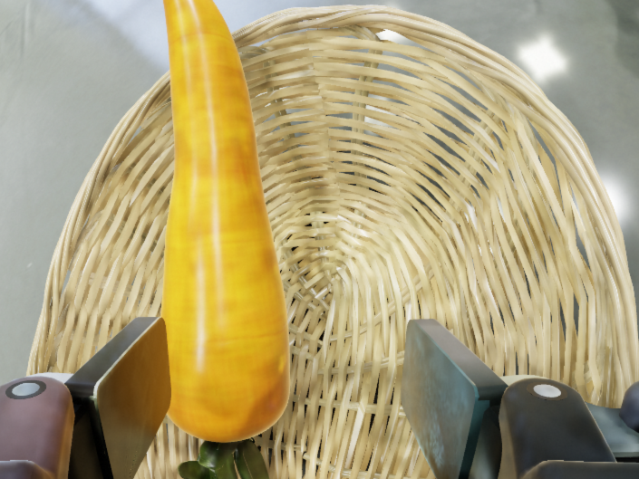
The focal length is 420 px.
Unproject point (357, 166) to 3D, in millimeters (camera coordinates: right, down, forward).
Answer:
(13, -24, 137)

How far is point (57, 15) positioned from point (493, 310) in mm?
466

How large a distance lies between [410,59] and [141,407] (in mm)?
161

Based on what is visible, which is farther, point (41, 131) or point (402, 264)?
point (41, 131)

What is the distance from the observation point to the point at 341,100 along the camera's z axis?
12.5cm

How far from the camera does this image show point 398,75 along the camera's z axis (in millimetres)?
108

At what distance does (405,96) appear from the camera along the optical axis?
111 millimetres

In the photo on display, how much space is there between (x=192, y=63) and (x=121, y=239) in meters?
0.07

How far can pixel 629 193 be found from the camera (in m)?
0.12

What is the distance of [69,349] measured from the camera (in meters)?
0.12

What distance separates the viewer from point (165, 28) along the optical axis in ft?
0.78

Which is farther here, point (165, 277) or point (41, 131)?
point (41, 131)

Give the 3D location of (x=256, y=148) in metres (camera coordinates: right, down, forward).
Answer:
(-0.017, -0.025, 0.111)

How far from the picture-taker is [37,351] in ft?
0.35

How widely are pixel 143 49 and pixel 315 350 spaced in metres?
0.22

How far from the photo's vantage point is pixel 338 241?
5.54 inches

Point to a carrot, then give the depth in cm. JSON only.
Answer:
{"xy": [229, 364], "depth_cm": 9.7}

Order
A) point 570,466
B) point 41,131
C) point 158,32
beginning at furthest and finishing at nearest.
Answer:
point 41,131
point 158,32
point 570,466
